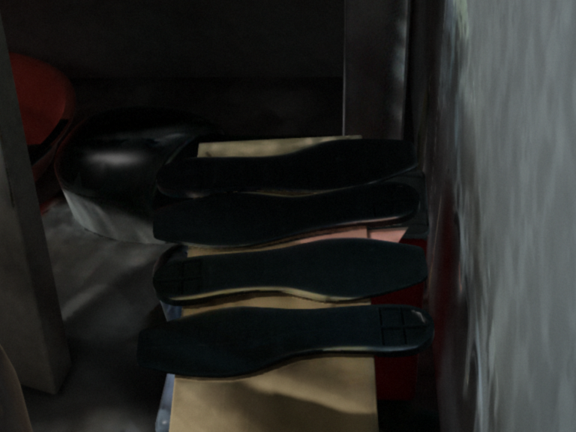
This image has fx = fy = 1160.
- Please estimate how far the black sole at pixel (193, 345) lies from the surface at (202, 175).
[A] 45 inches
[B] 9 inches
[C] 15 inches
[D] 26 inches
- B
- From the camera's point of view, is the surface at (355, 410) or the surface at (202, 175) farther away?
[A] the surface at (202, 175)
[B] the surface at (355, 410)
- A
- How far does the surface at (231, 229) sit from the surface at (112, 236)?
[A] 18 inches
[B] 9 inches
- A
- camera to the black sole at pixel (193, 345) distance pls
[A] 38 inches
[B] 23 inches
- A
- Which lies at the greater depth: the surface at (376, 298) or the surface at (112, 236)?
[A] the surface at (376, 298)
[B] the surface at (112, 236)
- B
- 70 inches — is the surface at (379, 190) closer than that to the camera?
[A] Yes
[B] No
- A
- please estimate depth for the surface at (231, 229)
[A] 92 inches
[B] 42 inches
- B
